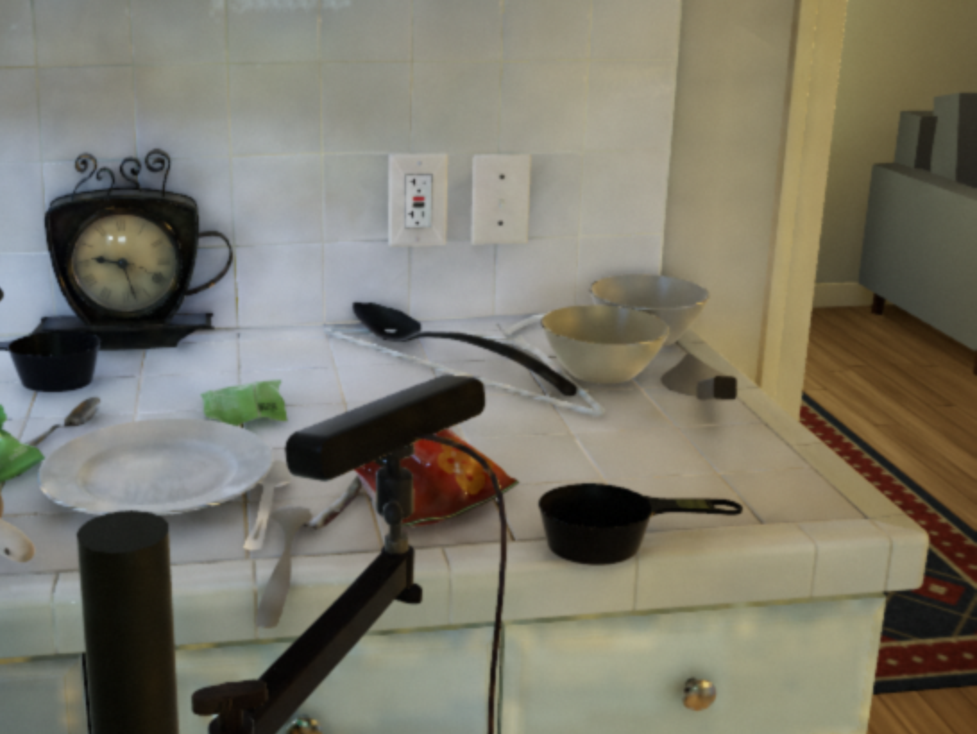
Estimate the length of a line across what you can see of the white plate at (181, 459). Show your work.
True size ≈ 21.1 cm
Opposite edges: (41, 467), (271, 467)
Size in pixels = 271 - 41 = 230 px
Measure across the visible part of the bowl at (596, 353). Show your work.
True size ≈ 12.4 cm
Opposite edges: (549, 343), (661, 343)
Size in pixels = 661 - 549 = 112 px
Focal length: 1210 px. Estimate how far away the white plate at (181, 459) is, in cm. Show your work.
Depth = focal length × true size / size in pixels = 1210 × 21.1 / 230 = 111.0 cm
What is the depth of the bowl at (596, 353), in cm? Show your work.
Depth = focal length × true size / size in pixels = 1210 × 12.4 / 112 = 134.0 cm
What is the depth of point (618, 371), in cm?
135.2
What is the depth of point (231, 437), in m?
1.176
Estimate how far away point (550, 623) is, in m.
1.021
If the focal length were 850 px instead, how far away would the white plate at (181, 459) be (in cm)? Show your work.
Depth = focal length × true size / size in pixels = 850 × 21.1 / 230 = 78.0 cm
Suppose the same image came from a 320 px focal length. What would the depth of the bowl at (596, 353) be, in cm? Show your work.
Depth = focal length × true size / size in pixels = 320 × 12.4 / 112 = 35.4 cm
